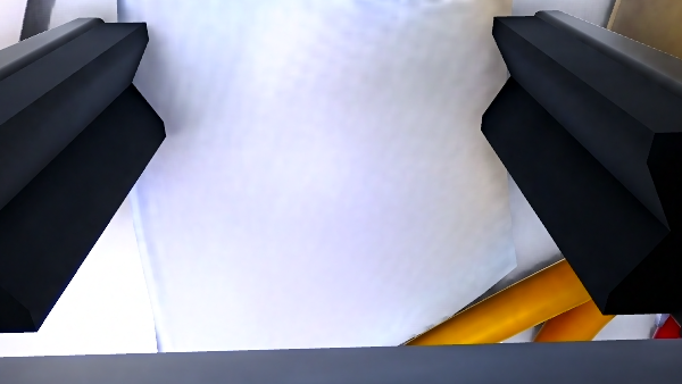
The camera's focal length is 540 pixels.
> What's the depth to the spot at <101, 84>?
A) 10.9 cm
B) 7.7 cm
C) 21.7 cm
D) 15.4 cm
B) 7.7 cm
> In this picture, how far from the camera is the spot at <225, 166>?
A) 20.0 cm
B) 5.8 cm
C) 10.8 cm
C) 10.8 cm
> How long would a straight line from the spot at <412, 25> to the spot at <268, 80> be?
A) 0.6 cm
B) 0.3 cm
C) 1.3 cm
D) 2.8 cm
D) 2.8 cm
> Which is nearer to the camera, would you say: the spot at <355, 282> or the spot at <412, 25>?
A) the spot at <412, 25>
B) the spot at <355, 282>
A) the spot at <412, 25>
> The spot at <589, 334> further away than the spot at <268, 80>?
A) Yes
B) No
A) Yes
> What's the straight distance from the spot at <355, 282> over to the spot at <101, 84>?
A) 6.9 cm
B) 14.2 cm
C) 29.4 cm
A) 6.9 cm
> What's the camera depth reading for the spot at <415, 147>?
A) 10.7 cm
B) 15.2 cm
A) 10.7 cm
